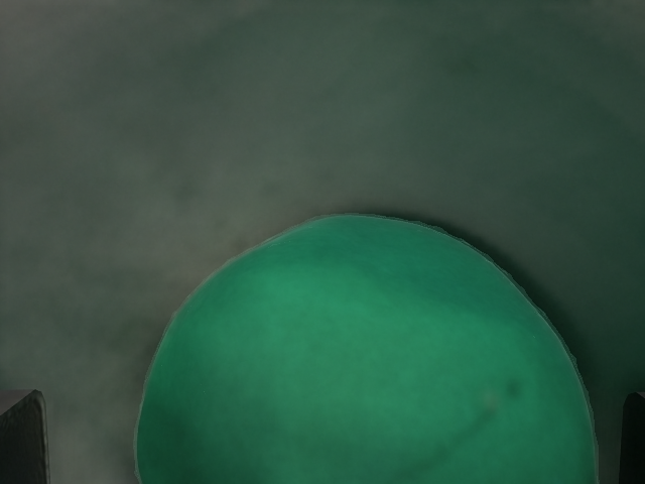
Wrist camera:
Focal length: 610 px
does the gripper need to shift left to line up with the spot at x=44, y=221 yes
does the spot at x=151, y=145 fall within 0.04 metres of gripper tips no
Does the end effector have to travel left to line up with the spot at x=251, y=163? yes
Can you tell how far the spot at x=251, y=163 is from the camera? roughly 0.117 metres
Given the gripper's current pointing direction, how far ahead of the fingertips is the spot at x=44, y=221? roughly 0.016 metres
